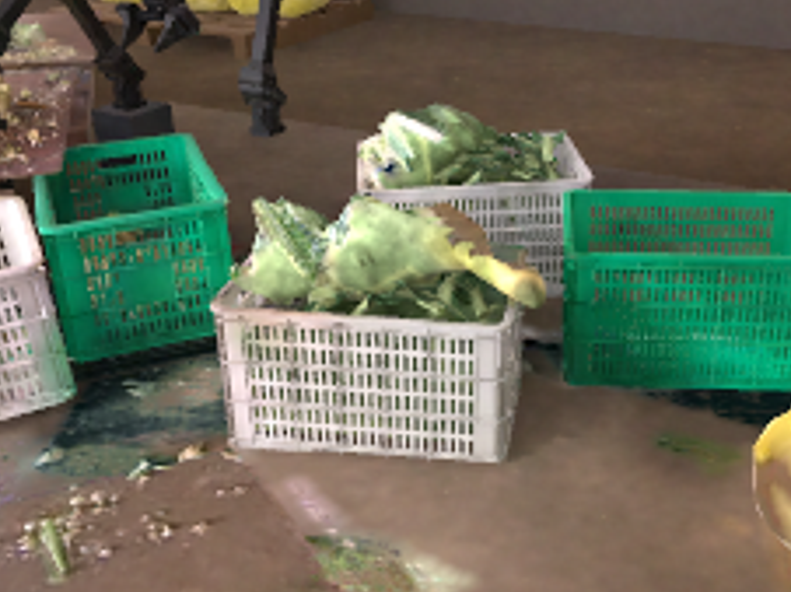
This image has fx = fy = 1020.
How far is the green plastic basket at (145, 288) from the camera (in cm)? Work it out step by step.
Physical span ≈ 34.2 cm
Edges: (49, 260), (227, 222)
Apparent span = √((227 − 49)² + (260 − 222)²) = 182 px
Distance from the camera = focal length × physical span ÷ apparent span = 1020 × 34.2 ÷ 182 = 191.7 cm
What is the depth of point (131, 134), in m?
2.584
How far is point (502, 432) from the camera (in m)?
1.805
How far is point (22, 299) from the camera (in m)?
1.831
